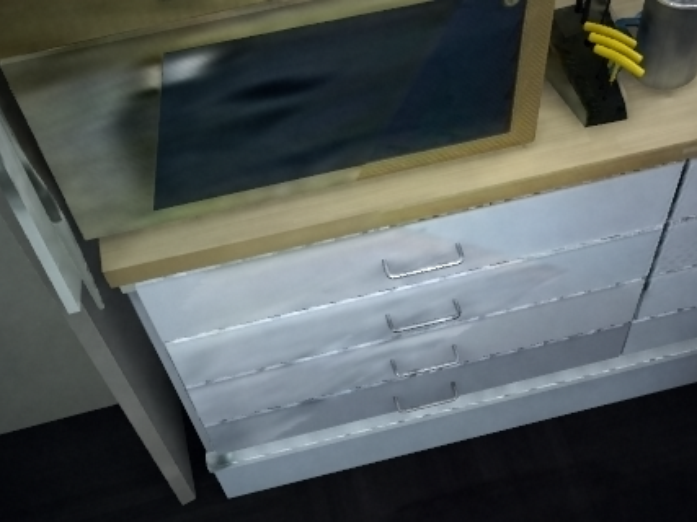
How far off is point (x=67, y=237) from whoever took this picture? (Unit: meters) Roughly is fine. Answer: Estimated at 1.2 metres.
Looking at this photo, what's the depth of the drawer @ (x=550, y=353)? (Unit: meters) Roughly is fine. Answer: I'd estimate 1.7 metres.
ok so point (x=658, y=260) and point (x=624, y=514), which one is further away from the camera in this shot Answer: My answer is point (x=624, y=514).
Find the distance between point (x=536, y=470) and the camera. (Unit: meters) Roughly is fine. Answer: About 2.0 metres from the camera.
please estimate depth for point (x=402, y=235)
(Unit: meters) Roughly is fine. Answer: Approximately 1.3 metres.
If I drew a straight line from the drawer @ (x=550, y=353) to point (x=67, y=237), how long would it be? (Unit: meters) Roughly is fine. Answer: Roughly 0.9 metres.
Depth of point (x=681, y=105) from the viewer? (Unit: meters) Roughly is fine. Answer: Somewhere near 1.3 metres.
